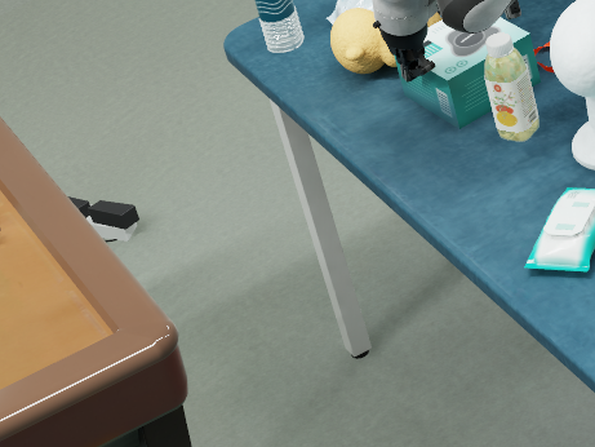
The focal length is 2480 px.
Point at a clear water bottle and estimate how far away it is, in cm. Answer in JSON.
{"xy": [283, 13], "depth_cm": 425.0}
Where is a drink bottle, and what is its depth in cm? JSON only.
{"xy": [505, 80], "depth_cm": 384.5}
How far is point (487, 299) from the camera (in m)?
4.821
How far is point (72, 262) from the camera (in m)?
3.841
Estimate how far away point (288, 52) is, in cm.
429.7
